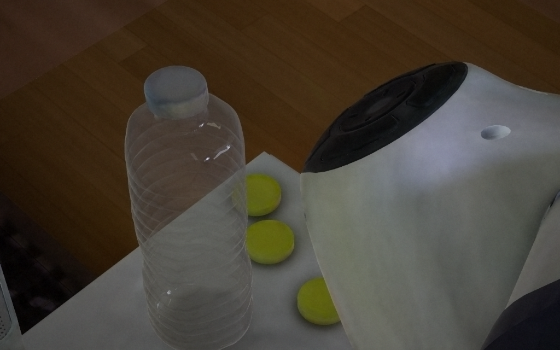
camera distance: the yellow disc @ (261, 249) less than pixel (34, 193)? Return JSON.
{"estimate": true}
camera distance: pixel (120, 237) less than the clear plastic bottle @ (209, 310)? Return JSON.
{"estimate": false}
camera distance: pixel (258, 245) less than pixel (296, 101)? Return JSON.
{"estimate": true}
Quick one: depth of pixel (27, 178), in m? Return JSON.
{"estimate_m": 1.75}
